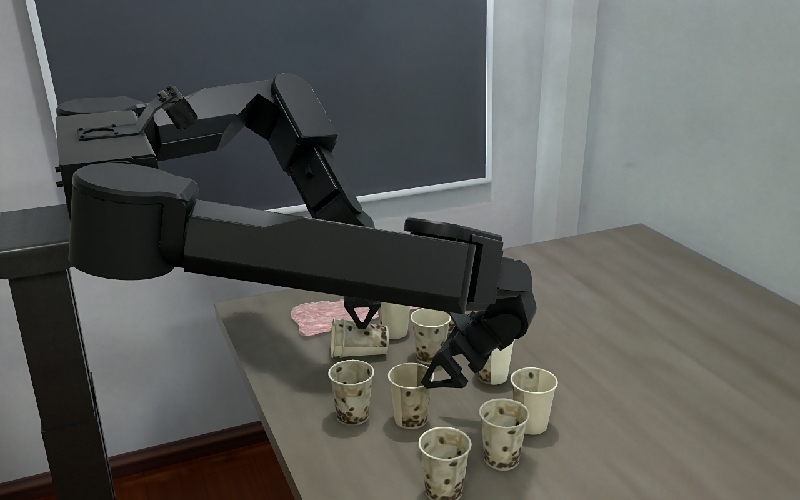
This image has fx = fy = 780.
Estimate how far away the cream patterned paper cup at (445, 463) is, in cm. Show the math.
True span ≈ 6.5 cm
Edge pixels: (422, 463), (466, 463)
Apparent span = 466 - 422 = 44 px
Depth = focal length × true span / apparent span = 780 × 6.5 / 44 = 115.2 cm
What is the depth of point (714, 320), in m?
1.67
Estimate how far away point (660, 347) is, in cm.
156.7
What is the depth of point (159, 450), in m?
2.34
